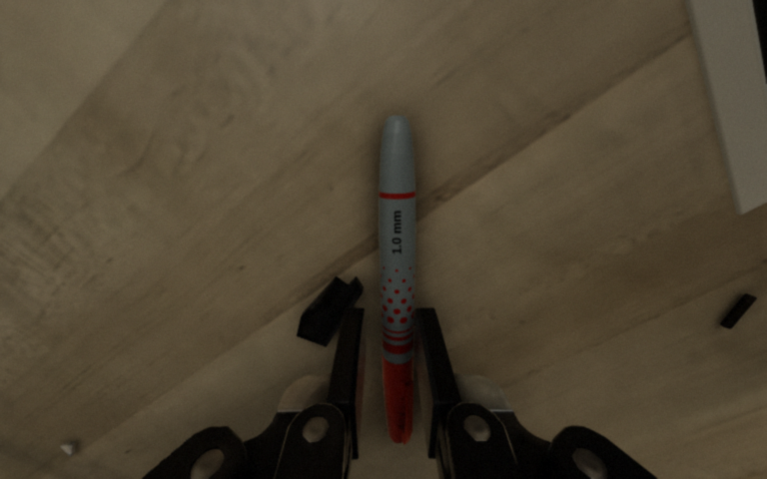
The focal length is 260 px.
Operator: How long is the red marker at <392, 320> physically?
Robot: 3.4 inches
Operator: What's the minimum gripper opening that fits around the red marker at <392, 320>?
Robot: 0.5 inches
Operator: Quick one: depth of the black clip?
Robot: 3.9 inches
